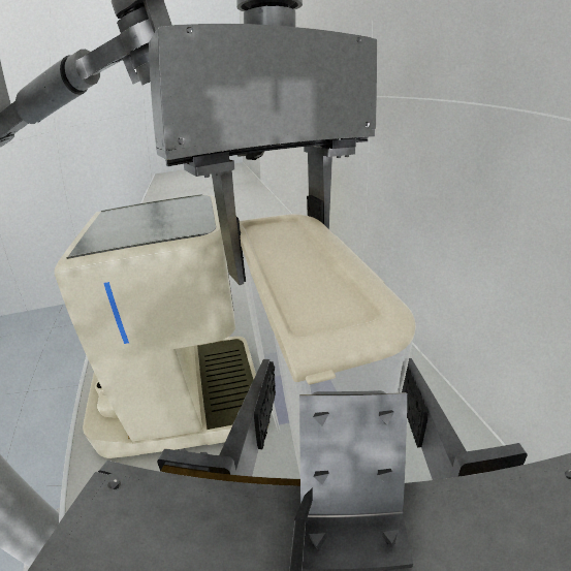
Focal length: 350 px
how far forward must the claw go to be level with the cream appliance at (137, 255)
Measure in mm. Format: JSON
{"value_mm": 104}
The cream appliance: lateral and vertical shift needed to align the TCP? Measure in mm. Format: JSON Positive means right and up.
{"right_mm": -175, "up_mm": 54}
